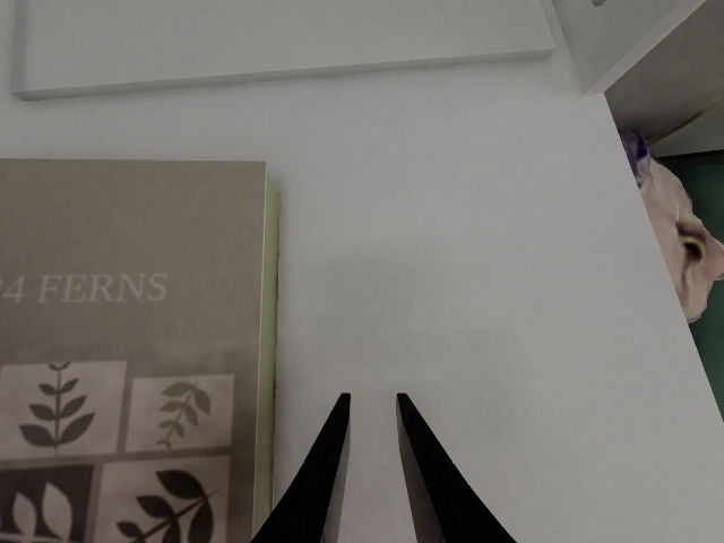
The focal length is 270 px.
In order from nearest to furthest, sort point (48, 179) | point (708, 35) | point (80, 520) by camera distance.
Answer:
point (80, 520)
point (48, 179)
point (708, 35)

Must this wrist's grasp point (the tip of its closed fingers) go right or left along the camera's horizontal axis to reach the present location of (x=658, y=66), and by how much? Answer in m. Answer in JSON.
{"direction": "right", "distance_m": 0.442}

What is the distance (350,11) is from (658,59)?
19.58 inches

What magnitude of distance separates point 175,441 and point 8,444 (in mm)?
68

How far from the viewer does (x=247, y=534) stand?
4.58 inches

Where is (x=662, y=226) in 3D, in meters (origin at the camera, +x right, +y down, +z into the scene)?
(0.528, -0.079, 0.483)

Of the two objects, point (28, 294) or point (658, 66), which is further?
point (658, 66)

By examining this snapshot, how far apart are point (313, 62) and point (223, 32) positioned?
68mm

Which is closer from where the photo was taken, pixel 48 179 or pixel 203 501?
pixel 203 501

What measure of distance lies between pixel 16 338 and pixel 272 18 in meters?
0.247

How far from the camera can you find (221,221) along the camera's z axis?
0.141 metres

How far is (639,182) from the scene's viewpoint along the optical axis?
0.491 metres

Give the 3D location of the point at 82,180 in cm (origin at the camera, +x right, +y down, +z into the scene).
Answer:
(-14.2, -4.6, 14.0)

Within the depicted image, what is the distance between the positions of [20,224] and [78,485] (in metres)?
0.123

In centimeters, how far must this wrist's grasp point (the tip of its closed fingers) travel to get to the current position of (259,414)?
5.9

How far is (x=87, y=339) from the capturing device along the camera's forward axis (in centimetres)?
12.6

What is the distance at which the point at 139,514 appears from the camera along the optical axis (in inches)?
4.53

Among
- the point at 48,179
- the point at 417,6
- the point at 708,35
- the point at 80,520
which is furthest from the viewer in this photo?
the point at 708,35

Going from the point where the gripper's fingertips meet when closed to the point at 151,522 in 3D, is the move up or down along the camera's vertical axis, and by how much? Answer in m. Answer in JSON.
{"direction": "down", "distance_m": 0.048}

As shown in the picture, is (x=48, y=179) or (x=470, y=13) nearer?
(x=48, y=179)

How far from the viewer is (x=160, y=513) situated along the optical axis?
11.6 cm

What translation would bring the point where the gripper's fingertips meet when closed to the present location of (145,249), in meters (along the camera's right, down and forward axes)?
(-0.112, -0.067, 0.017)

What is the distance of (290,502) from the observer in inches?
2.85

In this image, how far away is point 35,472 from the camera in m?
0.115

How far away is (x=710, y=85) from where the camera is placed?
0.474 metres

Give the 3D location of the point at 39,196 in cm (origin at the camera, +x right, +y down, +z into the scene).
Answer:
(-16.1, -3.7, 13.7)

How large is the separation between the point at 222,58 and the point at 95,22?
9.1cm
